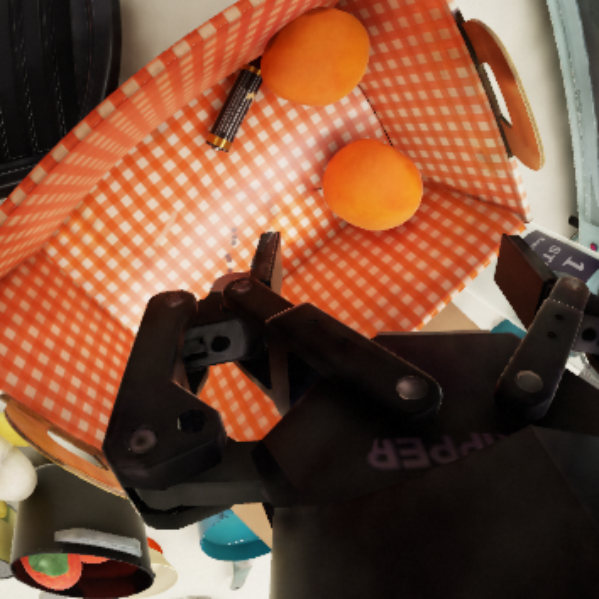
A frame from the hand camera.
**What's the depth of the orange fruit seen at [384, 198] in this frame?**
8.7 inches.

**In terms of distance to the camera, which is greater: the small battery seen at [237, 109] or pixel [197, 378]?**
The small battery seen at [237, 109].

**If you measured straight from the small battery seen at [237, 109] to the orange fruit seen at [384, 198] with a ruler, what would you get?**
3.6 inches.

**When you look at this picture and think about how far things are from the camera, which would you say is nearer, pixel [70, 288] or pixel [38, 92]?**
Pixel [38, 92].

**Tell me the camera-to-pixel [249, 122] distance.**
8.8 inches.

